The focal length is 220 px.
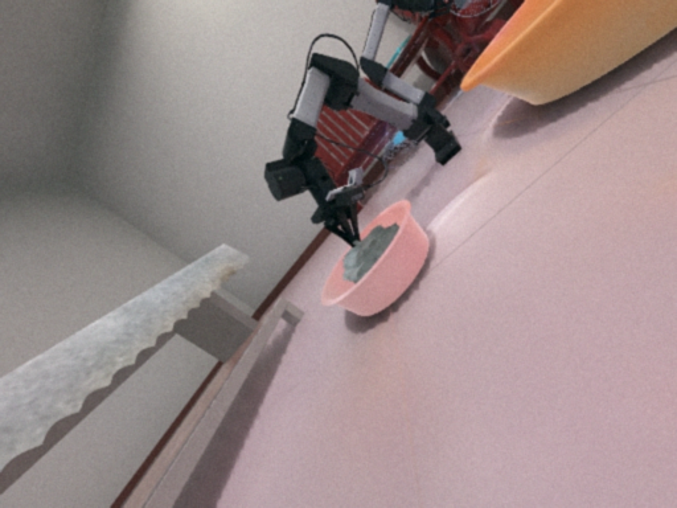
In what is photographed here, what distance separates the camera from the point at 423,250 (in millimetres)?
392

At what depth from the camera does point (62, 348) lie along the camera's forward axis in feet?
1.329

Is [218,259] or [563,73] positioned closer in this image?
[563,73]

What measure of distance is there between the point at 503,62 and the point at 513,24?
1.043 feet

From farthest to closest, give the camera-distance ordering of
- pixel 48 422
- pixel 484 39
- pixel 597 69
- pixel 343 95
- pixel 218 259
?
pixel 484 39, pixel 218 259, pixel 343 95, pixel 48 422, pixel 597 69

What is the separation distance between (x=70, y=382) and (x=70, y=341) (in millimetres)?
85

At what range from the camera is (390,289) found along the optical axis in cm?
37.1

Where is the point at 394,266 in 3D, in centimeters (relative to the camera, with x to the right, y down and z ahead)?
(9.1, 2.0, 36.1)

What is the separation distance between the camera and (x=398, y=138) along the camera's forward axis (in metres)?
1.332

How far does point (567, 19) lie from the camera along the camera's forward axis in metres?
0.274

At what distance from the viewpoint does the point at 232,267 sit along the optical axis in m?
0.776

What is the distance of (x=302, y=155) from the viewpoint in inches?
18.19

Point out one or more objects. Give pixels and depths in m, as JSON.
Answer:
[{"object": "dark red furniture", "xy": [426, 28], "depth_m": 1.331}, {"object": "pink plastic basin", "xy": [390, 281], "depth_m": 0.365}, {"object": "coffee table", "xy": [105, 359], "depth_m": 0.420}]

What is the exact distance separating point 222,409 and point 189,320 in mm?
605

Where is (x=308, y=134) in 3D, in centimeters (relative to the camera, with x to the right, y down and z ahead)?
(-6.1, -24.4, 45.4)

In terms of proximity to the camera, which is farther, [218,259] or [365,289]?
[218,259]

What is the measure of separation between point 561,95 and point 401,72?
1399mm

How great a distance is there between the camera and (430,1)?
83.4cm
